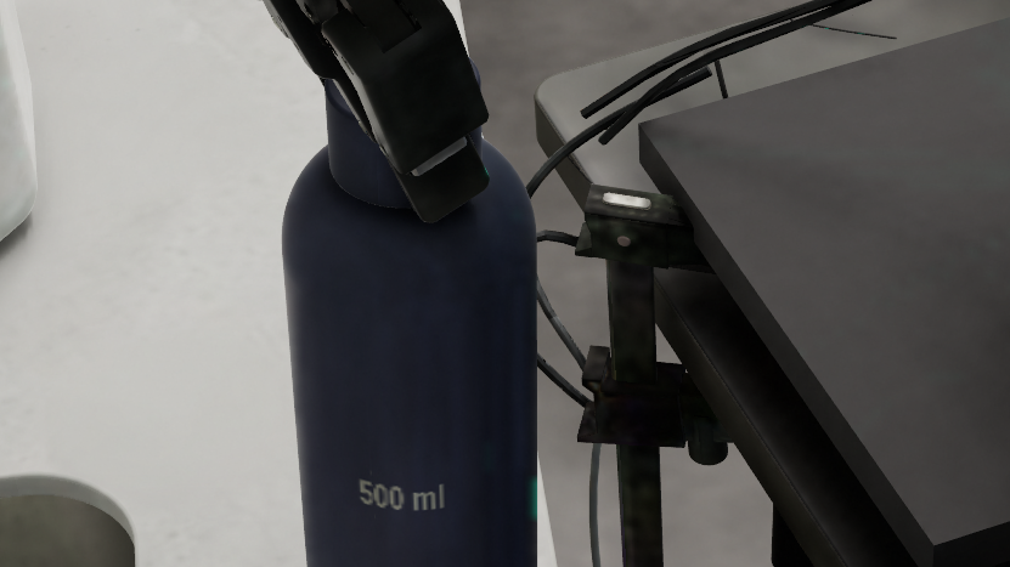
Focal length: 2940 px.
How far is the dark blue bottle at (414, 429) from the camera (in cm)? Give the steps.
Physical span: about 7.1 cm
Opposite edges: (296, 434), (537, 424)
Span in the image = sqrt((537 - 296)^2 + (434 - 424)^2) = 241 px
Depth = focal length * physical span / span in the image = 2940 * 7.1 / 241 = 86.6 cm
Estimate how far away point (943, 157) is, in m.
1.167
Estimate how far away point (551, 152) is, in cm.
130.0
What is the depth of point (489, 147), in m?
0.823
